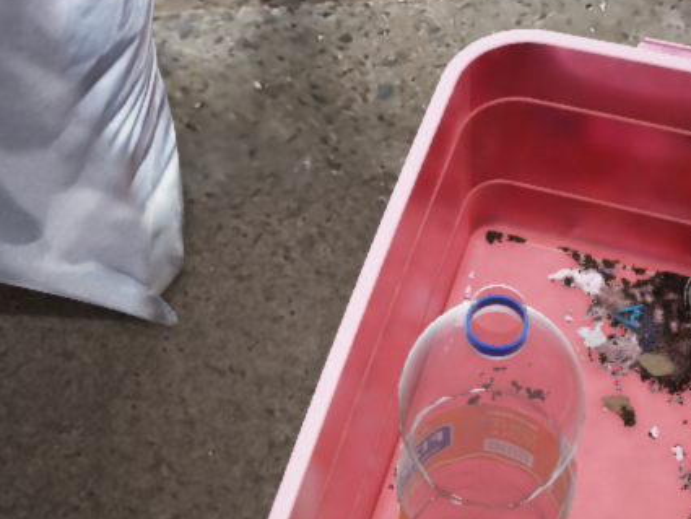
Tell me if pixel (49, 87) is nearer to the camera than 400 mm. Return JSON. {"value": false}
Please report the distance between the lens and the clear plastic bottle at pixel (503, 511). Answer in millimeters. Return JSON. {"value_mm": 674}
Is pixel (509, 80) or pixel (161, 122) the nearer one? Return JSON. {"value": "pixel (509, 80)"}
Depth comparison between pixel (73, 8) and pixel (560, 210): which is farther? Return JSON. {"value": "pixel (560, 210)"}
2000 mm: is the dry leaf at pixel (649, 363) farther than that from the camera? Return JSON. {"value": false}
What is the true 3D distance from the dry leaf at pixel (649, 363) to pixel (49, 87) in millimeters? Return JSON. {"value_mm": 491}
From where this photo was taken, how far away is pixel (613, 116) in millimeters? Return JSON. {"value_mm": 914}
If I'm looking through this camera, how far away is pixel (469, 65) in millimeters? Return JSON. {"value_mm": 878}
